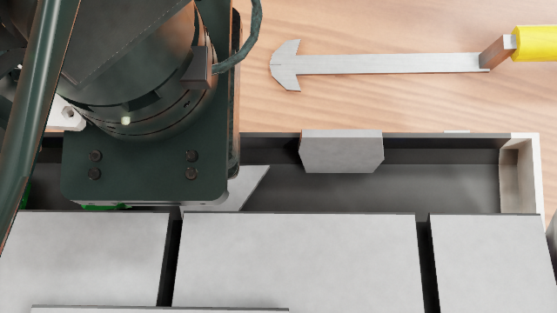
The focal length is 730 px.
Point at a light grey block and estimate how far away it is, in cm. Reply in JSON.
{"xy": [332, 149], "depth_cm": 37.3}
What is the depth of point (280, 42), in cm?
50.8
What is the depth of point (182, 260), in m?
0.32
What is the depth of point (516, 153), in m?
0.39
